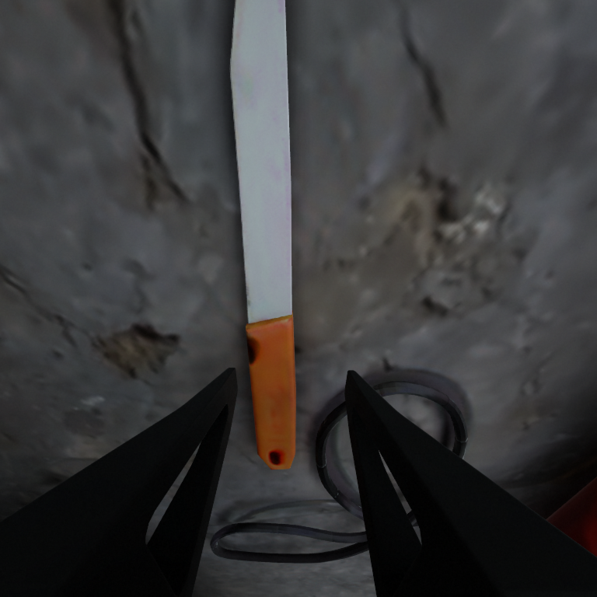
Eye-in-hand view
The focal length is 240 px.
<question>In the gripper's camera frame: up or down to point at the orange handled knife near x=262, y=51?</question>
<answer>up</answer>
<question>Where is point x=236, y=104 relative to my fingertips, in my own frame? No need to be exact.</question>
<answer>left 0.01 meters; up 0.10 meters; forward 0.01 meters</answer>
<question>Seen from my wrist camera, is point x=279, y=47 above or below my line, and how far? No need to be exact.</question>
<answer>up 0.11 meters</answer>
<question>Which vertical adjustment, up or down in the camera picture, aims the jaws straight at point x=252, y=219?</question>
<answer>up</answer>
